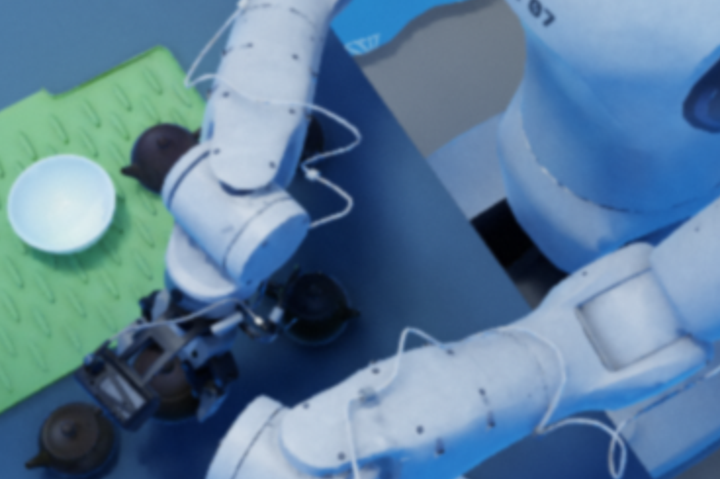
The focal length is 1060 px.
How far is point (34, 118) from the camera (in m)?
1.21
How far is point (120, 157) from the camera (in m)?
1.19
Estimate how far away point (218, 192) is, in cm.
79.7
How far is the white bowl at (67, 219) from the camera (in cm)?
110.0
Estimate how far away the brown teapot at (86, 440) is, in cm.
102.0
